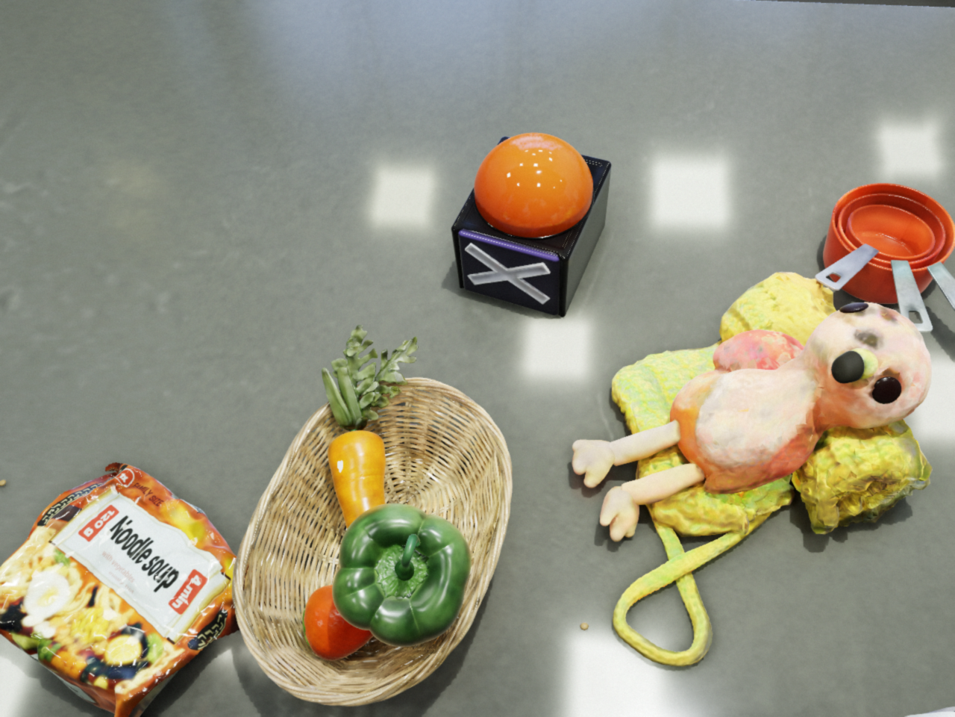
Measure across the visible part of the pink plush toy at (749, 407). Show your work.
True size ~ 10.1 cm
Edges: (719, 345), (784, 476)
Size in pixels = sqrt((784 - 719)**2 + (476 - 345)**2) = 146 px
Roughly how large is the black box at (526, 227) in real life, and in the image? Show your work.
True size ~ 13.6 cm
Edges: (496, 298), (565, 141)
Size in pixels = sqrt((565 - 496)**2 + (298 - 141)**2) = 171 px
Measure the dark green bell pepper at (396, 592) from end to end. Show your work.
True size ~ 7.8 cm
Edges: (385, 643), (417, 507)
Size in pixels = sqrt((417 - 385)**2 + (643 - 507)**2) = 140 px
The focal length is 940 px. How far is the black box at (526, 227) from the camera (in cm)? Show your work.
Distance from the camera = focal length * true size / size in pixels = 940 * 13.6 / 171 = 74.8 cm
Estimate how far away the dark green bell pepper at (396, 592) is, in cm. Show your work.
Distance from the camera = focal length * true size / size in pixels = 940 * 7.8 / 140 = 52.4 cm
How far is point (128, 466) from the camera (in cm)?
66.5
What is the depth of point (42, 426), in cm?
72.3
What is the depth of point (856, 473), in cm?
59.5
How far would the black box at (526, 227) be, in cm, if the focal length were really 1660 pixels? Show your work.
Distance from the camera = focal length * true size / size in pixels = 1660 * 13.6 / 171 = 132.0 cm
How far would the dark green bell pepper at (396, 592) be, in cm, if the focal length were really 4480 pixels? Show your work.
Distance from the camera = focal length * true size / size in pixels = 4480 * 7.8 / 140 = 249.6 cm
